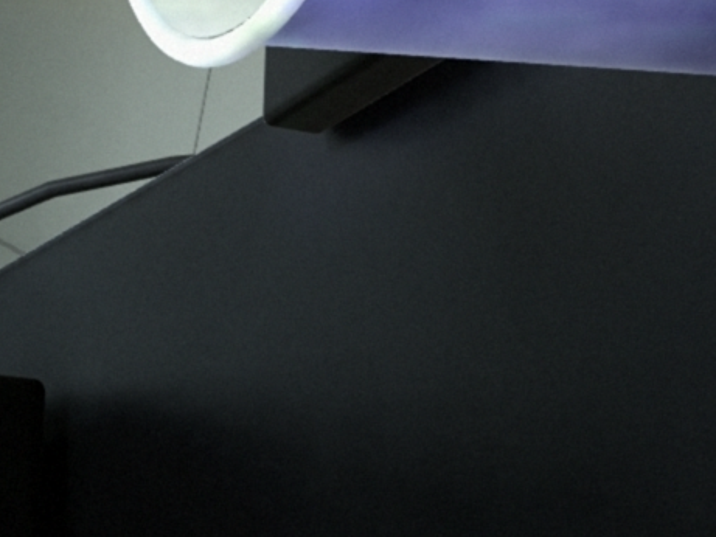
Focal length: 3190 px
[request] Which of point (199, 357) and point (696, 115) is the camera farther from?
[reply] Point (199, 357).
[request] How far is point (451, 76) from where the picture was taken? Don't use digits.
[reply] Fifty-six centimetres.
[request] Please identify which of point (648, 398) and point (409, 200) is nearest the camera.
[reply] Point (648, 398).
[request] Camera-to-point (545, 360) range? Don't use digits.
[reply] Fifty-two centimetres.
